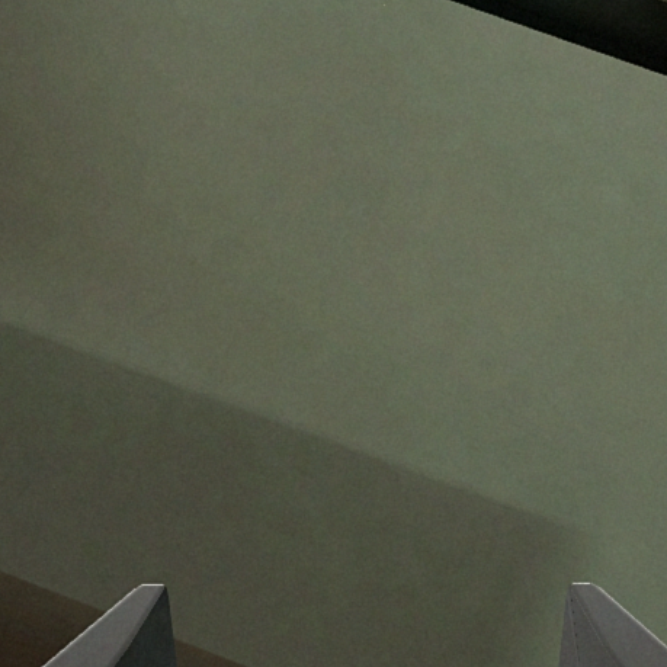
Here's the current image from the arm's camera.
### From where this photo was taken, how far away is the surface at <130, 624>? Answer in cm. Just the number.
9.6

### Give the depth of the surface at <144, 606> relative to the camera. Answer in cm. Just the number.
10.1

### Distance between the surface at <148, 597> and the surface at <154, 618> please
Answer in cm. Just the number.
0.2

